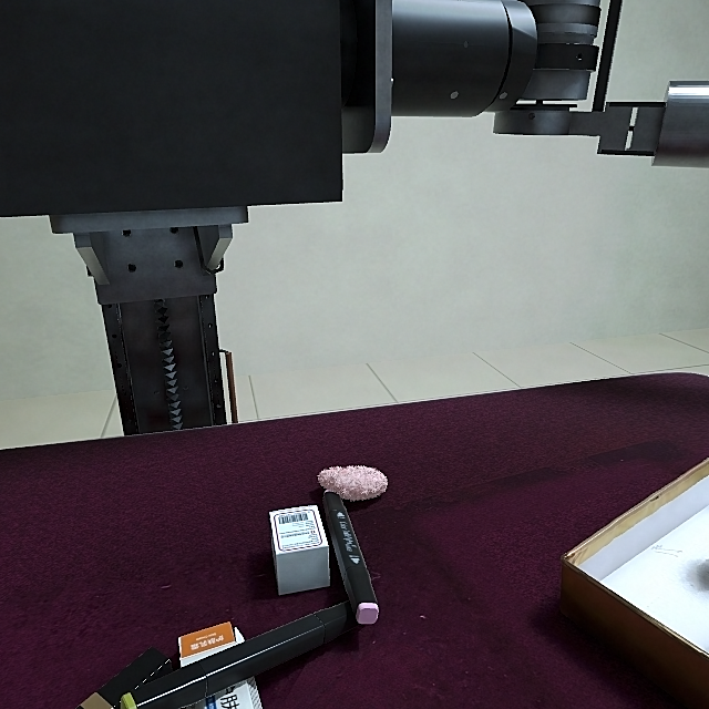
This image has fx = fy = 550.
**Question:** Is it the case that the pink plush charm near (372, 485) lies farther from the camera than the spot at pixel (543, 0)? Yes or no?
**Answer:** no

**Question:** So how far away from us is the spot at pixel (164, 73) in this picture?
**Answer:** approximately 42.3cm

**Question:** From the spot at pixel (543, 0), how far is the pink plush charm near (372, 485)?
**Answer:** approximately 51.2cm

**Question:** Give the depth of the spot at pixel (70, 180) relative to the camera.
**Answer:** approximately 42.2cm

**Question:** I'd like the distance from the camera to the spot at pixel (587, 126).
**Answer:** approximately 60.4cm

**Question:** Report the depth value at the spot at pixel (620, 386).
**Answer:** approximately 68.7cm

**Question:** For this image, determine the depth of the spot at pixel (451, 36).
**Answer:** approximately 51.6cm

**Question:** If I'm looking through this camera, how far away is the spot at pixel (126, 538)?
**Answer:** approximately 42.2cm

